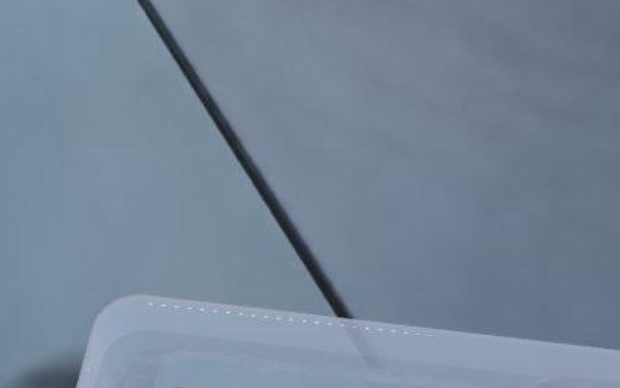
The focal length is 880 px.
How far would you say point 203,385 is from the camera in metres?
0.112

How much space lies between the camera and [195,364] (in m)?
0.114

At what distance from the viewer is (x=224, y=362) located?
11.5cm

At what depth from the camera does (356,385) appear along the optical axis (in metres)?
0.114
